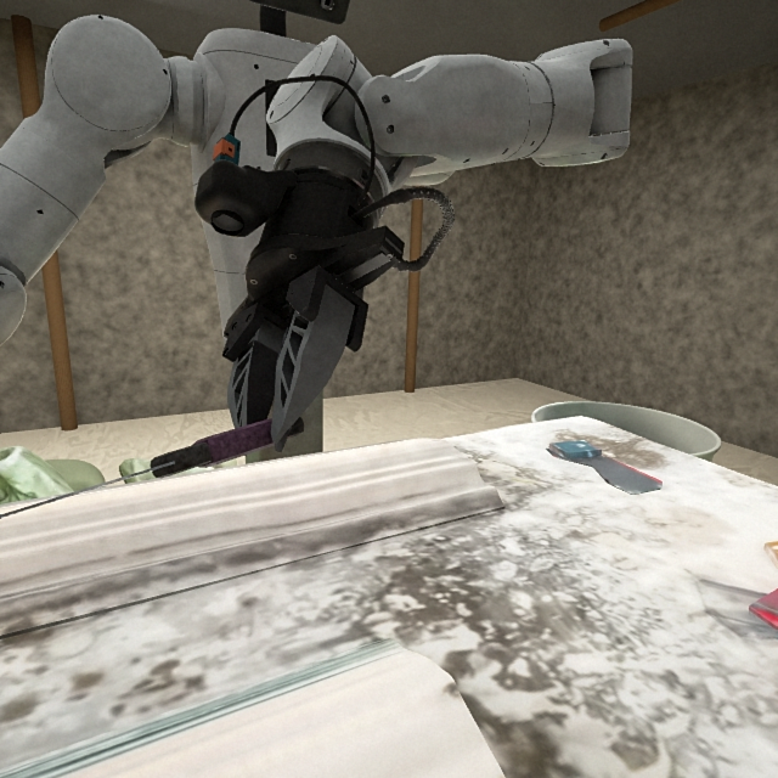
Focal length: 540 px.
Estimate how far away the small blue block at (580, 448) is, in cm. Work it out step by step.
Real size ≈ 4.6 cm
Endpoints: (553, 451), (599, 447)
Apparent size = √((599 - 553)² + (451 - 447)²) = 46 px
Depth = focal length · real size / apparent size = 540 · 4.6 / 46 = 54.0 cm
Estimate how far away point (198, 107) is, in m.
0.62
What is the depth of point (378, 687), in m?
0.23
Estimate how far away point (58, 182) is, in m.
0.56
